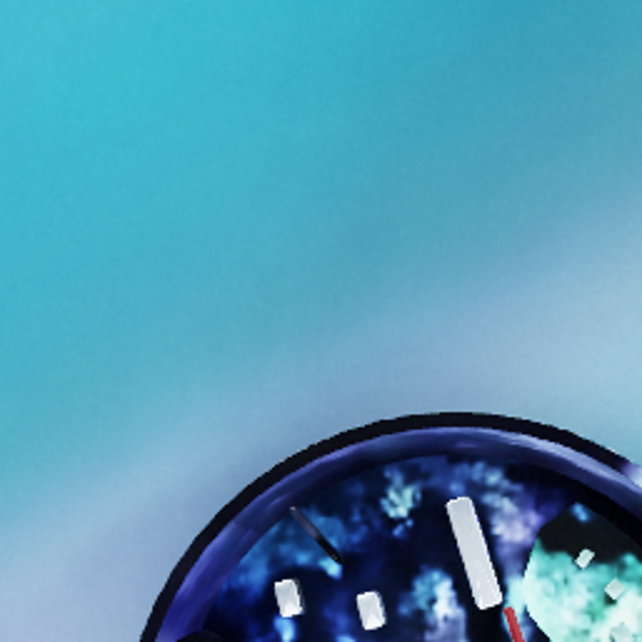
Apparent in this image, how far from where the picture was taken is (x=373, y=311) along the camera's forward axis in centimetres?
16.8

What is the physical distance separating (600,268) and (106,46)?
0.172 ft

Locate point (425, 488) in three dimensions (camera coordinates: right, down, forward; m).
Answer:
(0.009, 0.015, 0.158)

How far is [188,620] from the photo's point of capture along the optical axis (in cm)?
15.5

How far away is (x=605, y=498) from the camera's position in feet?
0.51

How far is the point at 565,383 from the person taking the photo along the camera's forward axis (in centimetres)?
16.5

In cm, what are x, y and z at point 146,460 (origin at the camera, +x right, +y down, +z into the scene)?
(-1.7, 1.3, 16.8)

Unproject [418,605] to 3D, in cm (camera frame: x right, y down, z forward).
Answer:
(0.9, 2.6, 15.6)

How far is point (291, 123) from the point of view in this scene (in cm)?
17.1

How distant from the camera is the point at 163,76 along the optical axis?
6.82 inches

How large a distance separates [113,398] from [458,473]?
0.114 feet

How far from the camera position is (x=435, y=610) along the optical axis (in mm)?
156

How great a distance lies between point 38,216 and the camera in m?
0.17

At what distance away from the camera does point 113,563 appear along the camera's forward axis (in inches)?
6.58
